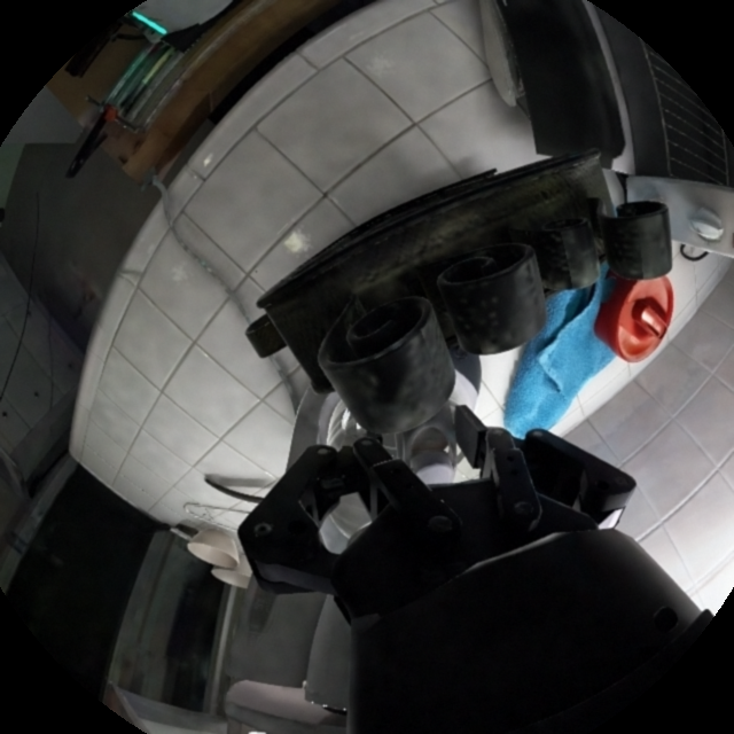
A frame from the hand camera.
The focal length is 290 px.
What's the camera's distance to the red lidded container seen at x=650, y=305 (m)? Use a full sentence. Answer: The distance between the lens and the red lidded container seen at x=650, y=305 is 0.227 m.
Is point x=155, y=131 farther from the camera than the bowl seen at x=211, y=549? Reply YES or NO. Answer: NO.
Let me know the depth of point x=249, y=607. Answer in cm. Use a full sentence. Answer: The estimated depth of point x=249, y=607 from the camera is 13.1 cm.
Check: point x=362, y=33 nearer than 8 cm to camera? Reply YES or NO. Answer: NO.
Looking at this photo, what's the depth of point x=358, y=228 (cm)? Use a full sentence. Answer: Point x=358, y=228 lies at roughly 23.4 cm from the camera.
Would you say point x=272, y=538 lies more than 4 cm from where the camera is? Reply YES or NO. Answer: YES.
